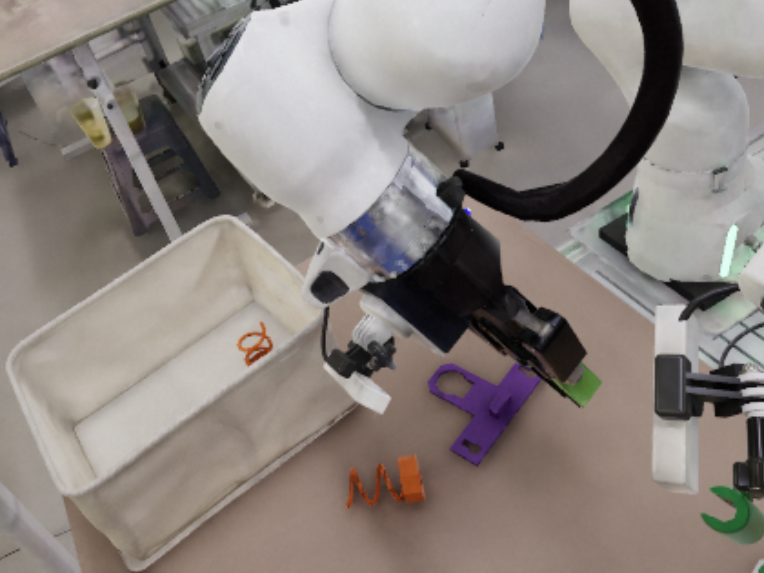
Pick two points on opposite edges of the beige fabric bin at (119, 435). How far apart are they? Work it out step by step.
True span ≈ 25.7 cm
Edge pixels: (105, 285), (256, 481)
Apparent span = sqrt((256 - 105)^2 + (481 - 285)^2) = 247 px
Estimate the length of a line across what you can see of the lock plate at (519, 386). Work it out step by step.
True span ≈ 9.1 cm
Edge pixels: (436, 369), (509, 423)
Apparent span = sqrt((509 - 436)^2 + (423 - 369)^2) = 91 px
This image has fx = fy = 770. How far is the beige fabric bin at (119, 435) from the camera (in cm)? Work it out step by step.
Distance from the camera = focal length * true span / apparent span = 770 * 25.7 / 247 = 80.1 cm
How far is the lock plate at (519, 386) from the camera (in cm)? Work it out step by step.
Distance from the camera = focal length * true span / apparent span = 770 * 9.1 / 91 = 77.0 cm
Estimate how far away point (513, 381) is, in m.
0.752
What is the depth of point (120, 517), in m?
0.669
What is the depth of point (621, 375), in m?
0.729
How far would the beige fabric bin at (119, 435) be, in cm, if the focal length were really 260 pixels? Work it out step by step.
Distance from the camera = focal length * true span / apparent span = 260 * 25.7 / 247 = 27.1 cm
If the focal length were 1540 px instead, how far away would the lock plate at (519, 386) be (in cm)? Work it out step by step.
Distance from the camera = focal length * true span / apparent span = 1540 * 9.1 / 91 = 154.0 cm
